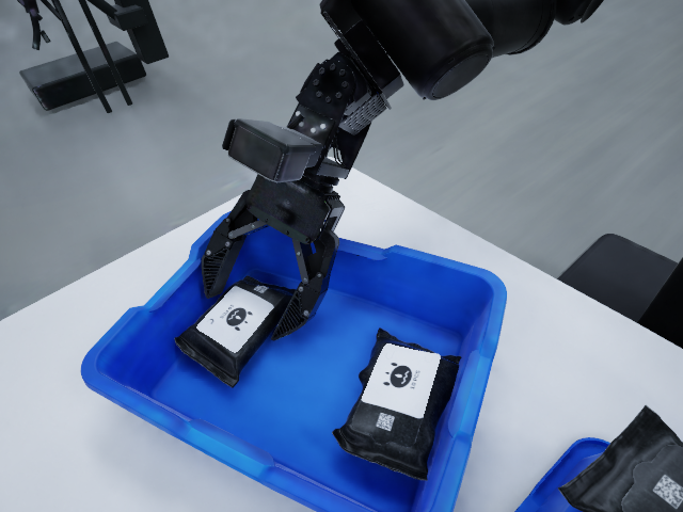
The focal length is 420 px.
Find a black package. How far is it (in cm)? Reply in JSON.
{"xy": [236, 336], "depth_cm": 41.9}
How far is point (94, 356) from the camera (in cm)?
35.9
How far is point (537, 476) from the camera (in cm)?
33.6
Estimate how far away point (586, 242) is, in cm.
152.9
